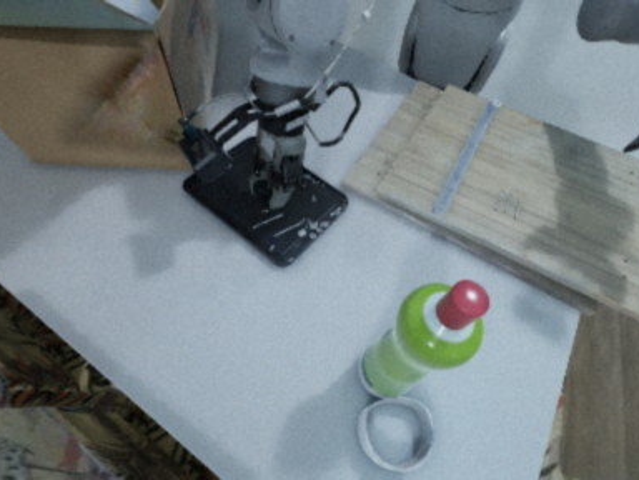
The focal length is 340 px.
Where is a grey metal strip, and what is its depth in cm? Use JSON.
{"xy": [481, 122], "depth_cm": 67.3}
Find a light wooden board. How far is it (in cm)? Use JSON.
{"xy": [574, 194], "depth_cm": 59.1}
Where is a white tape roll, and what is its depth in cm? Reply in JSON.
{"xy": [421, 414], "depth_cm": 39.9}
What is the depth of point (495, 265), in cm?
53.4
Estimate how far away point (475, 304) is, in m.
0.224
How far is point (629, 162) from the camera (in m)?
0.652
